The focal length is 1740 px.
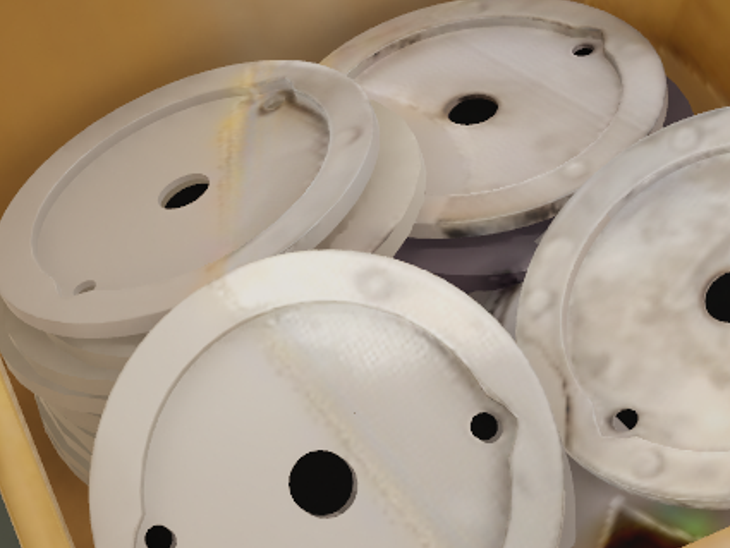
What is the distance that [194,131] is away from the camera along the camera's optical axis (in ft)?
1.32

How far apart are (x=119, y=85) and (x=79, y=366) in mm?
86

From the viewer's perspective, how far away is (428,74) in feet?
1.39

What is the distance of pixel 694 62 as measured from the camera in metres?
0.41

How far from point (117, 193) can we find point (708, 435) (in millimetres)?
144

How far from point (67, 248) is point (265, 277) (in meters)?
0.06

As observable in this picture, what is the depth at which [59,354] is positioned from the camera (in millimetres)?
366

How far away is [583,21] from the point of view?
424 mm

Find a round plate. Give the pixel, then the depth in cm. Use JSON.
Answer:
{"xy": [480, 545], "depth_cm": 32.9}

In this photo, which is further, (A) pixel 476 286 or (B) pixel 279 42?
(B) pixel 279 42

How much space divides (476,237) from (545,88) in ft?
0.17

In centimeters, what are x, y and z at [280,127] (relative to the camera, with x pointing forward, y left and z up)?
(38.9, 1.9, 3.3)

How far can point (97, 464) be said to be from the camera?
335 millimetres

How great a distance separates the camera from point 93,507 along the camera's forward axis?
33.4 centimetres

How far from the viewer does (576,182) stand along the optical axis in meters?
0.38

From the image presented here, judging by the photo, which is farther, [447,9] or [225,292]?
[447,9]

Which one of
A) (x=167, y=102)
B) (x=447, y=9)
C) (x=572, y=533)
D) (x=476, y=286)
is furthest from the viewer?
(x=447, y=9)

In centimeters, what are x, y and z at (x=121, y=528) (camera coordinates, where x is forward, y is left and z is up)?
(33.3, 4.7, -4.8)
